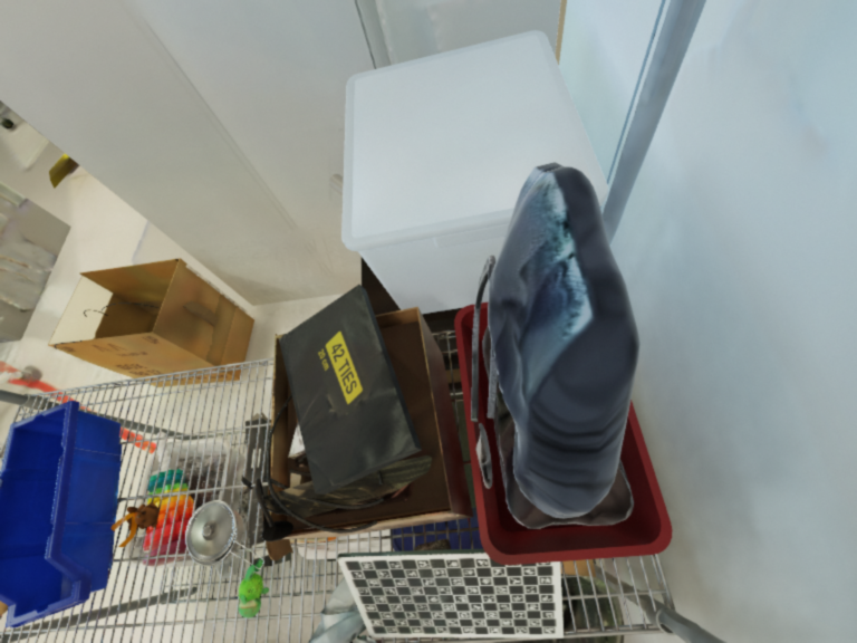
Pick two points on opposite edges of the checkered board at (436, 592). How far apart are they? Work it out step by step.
Actual span ≈ 29.7 cm
Edges: (351, 592), (561, 594)
Span in pixels = √((561 − 351)² + (594 − 592)²) = 210 px
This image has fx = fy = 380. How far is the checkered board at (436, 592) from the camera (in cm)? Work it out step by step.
Depth = focal length × actual span / span in pixels = 380 × 29.7 / 210 = 53.7 cm
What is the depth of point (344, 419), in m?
0.50
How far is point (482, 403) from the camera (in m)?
0.73
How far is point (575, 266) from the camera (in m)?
0.30
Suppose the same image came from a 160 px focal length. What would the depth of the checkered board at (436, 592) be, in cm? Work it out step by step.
Depth = focal length × actual span / span in pixels = 160 × 29.7 / 210 = 22.6 cm
